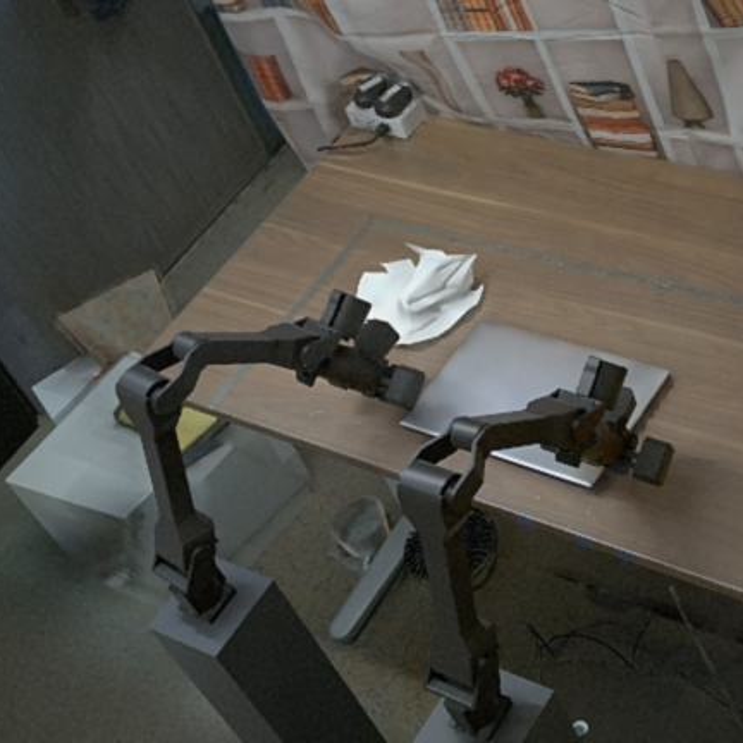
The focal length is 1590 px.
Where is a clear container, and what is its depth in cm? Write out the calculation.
Pixel: (360, 518)
Edges: (338, 505), (385, 543)
Span in pixels = √((385 - 338)² + (543 - 505)²) = 60 px
True span ≈ 13.7 cm
Depth = focal length × true span / span in pixels = 1590 × 13.7 / 60 = 363.1 cm
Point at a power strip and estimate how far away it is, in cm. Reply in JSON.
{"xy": [391, 102], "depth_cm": 293.5}
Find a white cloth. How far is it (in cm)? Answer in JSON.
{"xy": [427, 312], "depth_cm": 257.4}
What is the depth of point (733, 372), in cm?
235.8
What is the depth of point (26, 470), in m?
3.47
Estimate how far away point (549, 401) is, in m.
2.04
